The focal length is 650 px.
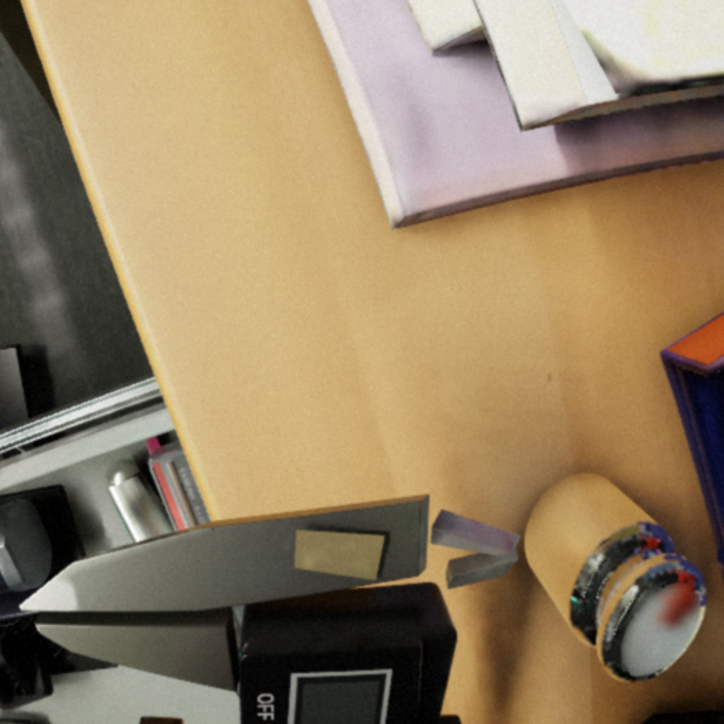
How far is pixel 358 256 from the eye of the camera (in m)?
0.182

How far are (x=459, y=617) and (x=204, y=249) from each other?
14.6cm

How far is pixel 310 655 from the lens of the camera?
80 millimetres

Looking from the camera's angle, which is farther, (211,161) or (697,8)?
(211,161)

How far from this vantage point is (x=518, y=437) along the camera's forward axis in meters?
0.199

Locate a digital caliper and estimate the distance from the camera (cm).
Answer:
[366,698], 8.2 cm

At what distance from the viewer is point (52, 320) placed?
1055 mm

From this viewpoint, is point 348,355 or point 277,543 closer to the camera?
point 277,543

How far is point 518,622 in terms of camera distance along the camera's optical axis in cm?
21.3

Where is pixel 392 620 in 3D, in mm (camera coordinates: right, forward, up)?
(5, 87, -36)

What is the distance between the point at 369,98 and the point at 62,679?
15.21 inches

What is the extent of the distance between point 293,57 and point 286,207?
0.044m

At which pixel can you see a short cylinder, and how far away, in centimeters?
(628, 625), 14.3 centimeters

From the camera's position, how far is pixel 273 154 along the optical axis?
173 millimetres

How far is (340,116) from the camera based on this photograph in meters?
0.174

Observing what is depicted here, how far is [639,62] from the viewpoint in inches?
3.84

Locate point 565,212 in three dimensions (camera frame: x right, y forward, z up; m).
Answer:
(0.062, 0.188, 0.046)

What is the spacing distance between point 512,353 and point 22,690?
337mm

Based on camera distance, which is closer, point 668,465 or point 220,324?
point 220,324
